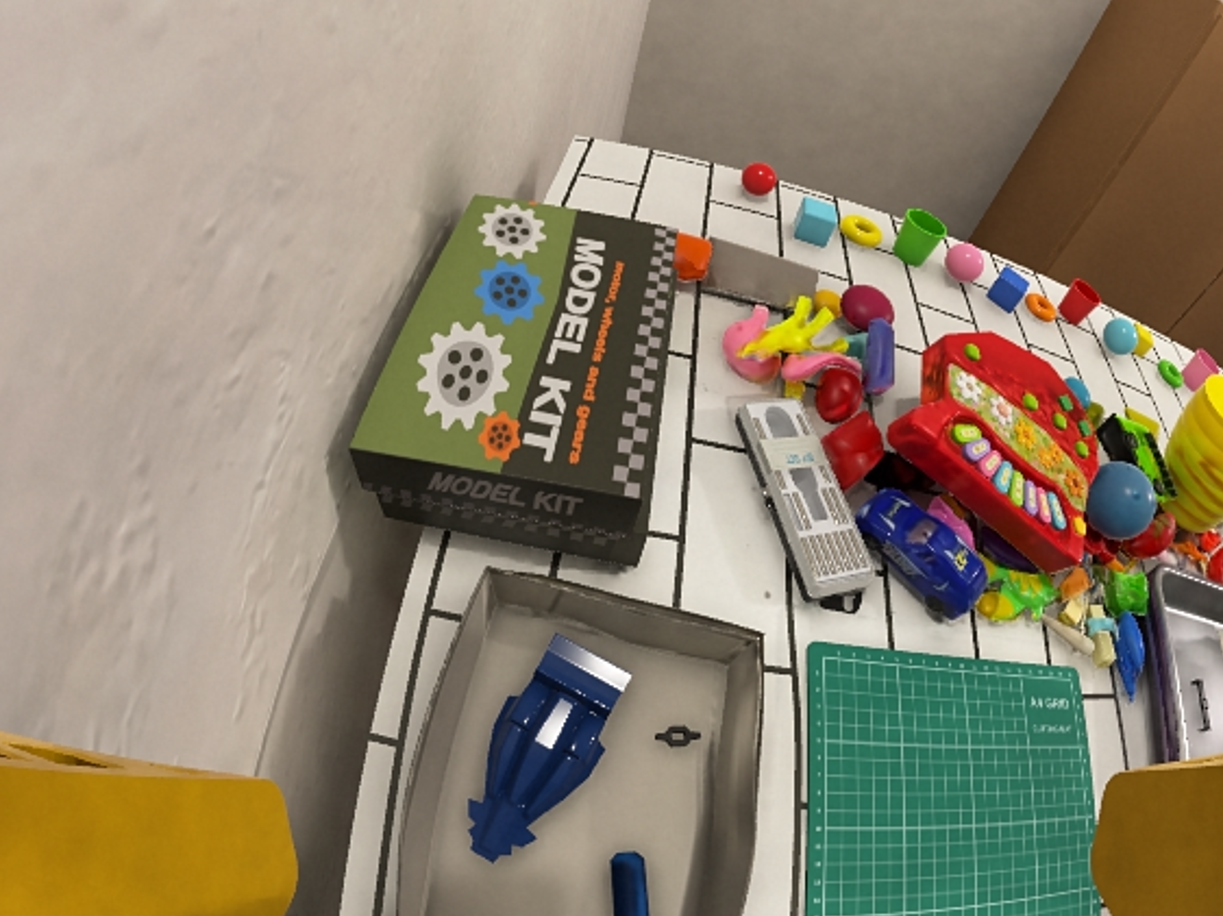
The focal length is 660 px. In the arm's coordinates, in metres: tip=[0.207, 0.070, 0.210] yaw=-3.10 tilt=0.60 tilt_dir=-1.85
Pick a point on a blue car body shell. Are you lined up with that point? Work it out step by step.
Blue car body shell: at (532, 760)
Where the gripper would land, going straight down: (566, 861)
Gap right in the image ≈ -0.019 m
Gap up in the image ≈ 0.048 m
Image right, in the arm's axes = (cos(yaw), sin(yaw)) = (cos(-3.10), sin(-3.10)) = (-0.999, -0.042)
Image up, in the arm's axes = (-sin(yaw), cos(yaw)) = (0.042, -0.999)
Move = gap right × image right + gap up × image up = -0.019 × (-0.999, -0.042) + 0.048 × (0.042, -0.999) = (0.021, -0.047) m
Goal = tip + move = (0.207, 0.070) + (0.021, -0.047) = (0.228, 0.023) m
Length of the move = √(0.021² + (-0.047)²) = 0.051 m
Lined up (within 0.02 m)? 0.051 ≥ 0.02, so no
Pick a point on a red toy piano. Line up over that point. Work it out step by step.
Red toy piano: at (1002, 397)
Where the gripper would land, going straight down: (566, 861)
Gap right in the image ≈ 0.275 m
Gap up in the image ≈ 0.284 m
Image right, in the arm's axes = (cos(yaw), sin(yaw)) = (cos(-3.10), sin(-3.10)) = (-0.999, -0.042)
Image up, in the arm's axes = (-sin(yaw), cos(yaw)) = (0.042, -0.999)
Move = gap right × image right + gap up × image up = 0.275 × (-0.999, -0.042) + 0.284 × (0.042, -0.999) = (-0.263, -0.295) m
Goal = tip + move = (0.207, 0.070) + (-0.263, -0.295) = (-0.056, -0.225) m
Length of the move = √((-0.263)² + (-0.295)²) = 0.395 m
Lined up before moving (within 0.02 m)? 0.395 ≥ 0.02, so no
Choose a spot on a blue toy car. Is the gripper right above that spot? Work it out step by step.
Blue toy car: at (943, 590)
Where the gripper would land, going straight down: (566, 861)
Gap right in the image ≈ 0.222 m
Gap up in the image ≈ 0.155 m
Image right, in the arm's axes = (cos(yaw), sin(yaw)) = (cos(-3.10), sin(-3.10)) = (-0.999, -0.042)
Image up, in the arm's axes = (-sin(yaw), cos(yaw)) = (0.042, -0.999)
Move = gap right × image right + gap up × image up = 0.222 × (-0.999, -0.042) + 0.155 × (0.042, -0.999) = (-0.215, -0.164) m
Goal = tip + move = (0.207, 0.070) + (-0.215, -0.164) = (-0.008, -0.094) m
Length of the move = √((-0.215)² + (-0.164)²) = 0.270 m
Lined up (within 0.02 m)? 0.270 ≥ 0.02, so no
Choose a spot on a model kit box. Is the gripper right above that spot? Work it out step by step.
Model kit box: at (566, 370)
Where the gripper would land, going straight down: (566, 861)
Gap right in the image ≈ -0.020 m
Gap up in the image ≈ 0.237 m
Image right, in the arm's axes = (cos(yaw), sin(yaw)) = (cos(-3.10), sin(-3.10)) = (-0.999, -0.042)
Image up, in the arm's axes = (-sin(yaw), cos(yaw)) = (0.042, -0.999)
Move = gap right × image right + gap up × image up = -0.020 × (-0.999, -0.042) + 0.237 × (0.042, -0.999) = (0.030, -0.236) m
Goal = tip + move = (0.207, 0.070) + (0.030, -0.236) = (0.237, -0.166) m
Length of the move = √(0.030² + (-0.236)²) = 0.238 m
Lined up (within 0.02 m)? 0.238 ≥ 0.02, so no
